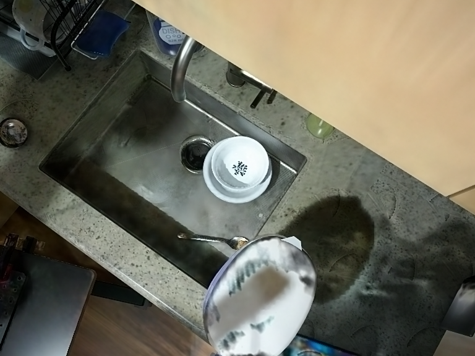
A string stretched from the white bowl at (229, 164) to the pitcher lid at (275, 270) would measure 50.5cm.
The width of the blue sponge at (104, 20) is 7.1cm.
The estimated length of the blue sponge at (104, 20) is 11.6cm.
